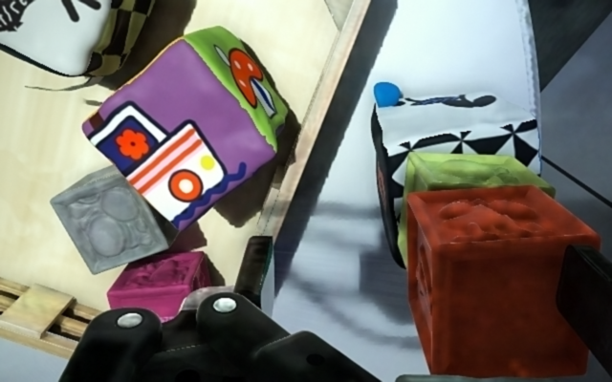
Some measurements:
Q: What does the arm have to do, in the gripper's frame, to bring its fingertips to the patterned cube seen at (479, 132) (m)? Reply in plain English.
A: 0.053 metres to the right, 0.015 metres up and 0.111 metres forward to reach the patterned cube seen at (479, 132).
Q: Measure the sideways offset of the purple picture cube seen at (143, 127) from the jaws. Measure in m. Answer in a sentence.
A: It comes to 0.119 metres to the left.
Q: What is the two-direction offset between the gripper axis and the point at (70, 109) (m)? Answer in a sentence.
A: Jog 0.194 metres to the left and 0.011 metres up.
Q: As the gripper's camera sees it, which way, up or down, to aim at the purple picture cube seen at (143, 127)? Answer in a sentence.
A: That's a move up.
Q: Please say if the point at (87, 244) is on the left or right of the tool. Tell me briefly.
A: Left!
Q: distance gripper fingertips→the point at (106, 306) (m)? Tell me briefly.
A: Close to 0.302 metres.
